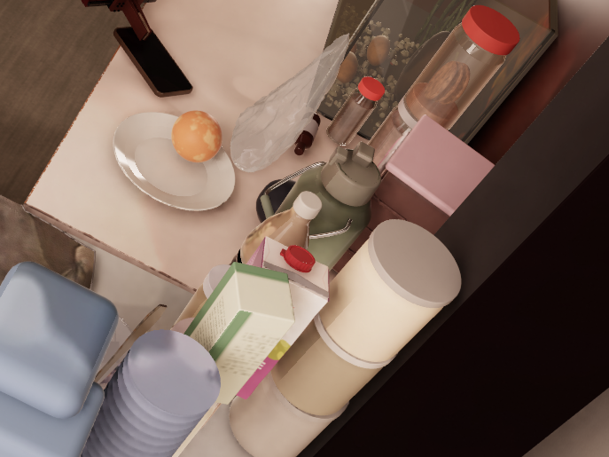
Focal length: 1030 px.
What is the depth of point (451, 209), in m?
1.366
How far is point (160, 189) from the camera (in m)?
1.479
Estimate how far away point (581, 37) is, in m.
1.556
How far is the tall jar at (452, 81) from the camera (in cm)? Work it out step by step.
Physical size: about 8.9 cm
Edge pixels: (428, 63), (475, 98)
Size in the image = sqrt((475 - 428)^2 + (98 - 63)^2) = 59 px
Distance = focal length * physical size / size in the image = 1030 * 8.9 / 59 = 155.4 cm
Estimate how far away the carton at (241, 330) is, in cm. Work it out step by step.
Physical size: about 7.9 cm
Edge pixels: (206, 301), (269, 353)
Size in the image = sqrt((269 - 206)^2 + (353 - 301)^2) = 82 px
Distance = focal length * physical size / size in the image = 1030 * 7.9 / 82 = 99.2 cm
